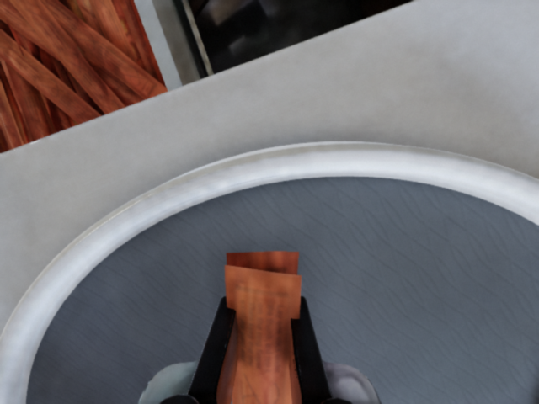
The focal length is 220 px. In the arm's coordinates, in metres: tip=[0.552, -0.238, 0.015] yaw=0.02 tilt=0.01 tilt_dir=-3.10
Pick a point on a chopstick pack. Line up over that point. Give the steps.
Chopstick pack: at (40, 20)
Going straight down, the gripper lands at: (265, 270)
Gap right in the image ≈ -0.231 m
Gap up in the image ≈ 0.194 m
Image right, in the arm's axes = (cos(yaw), sin(yaw)) = (cos(0.02), sin(0.02)) = (1.000, 0.020)
Image up, in the arm's axes = (-sin(yaw), cos(yaw)) = (-0.020, 1.000)
Move = gap right · image right + gap up · image up = -0.231 · (1.000, 0.020) + 0.194 · (-0.020, 1.000) = (-0.235, 0.189) m
Target = tip + move = (0.552, -0.238) + (-0.235, 0.189) = (0.317, -0.049) m
Distance to move = √((-0.235)² + 0.189²) = 0.302 m
Lined up already (within 0.02 m)? 0.302 ≥ 0.02, so no
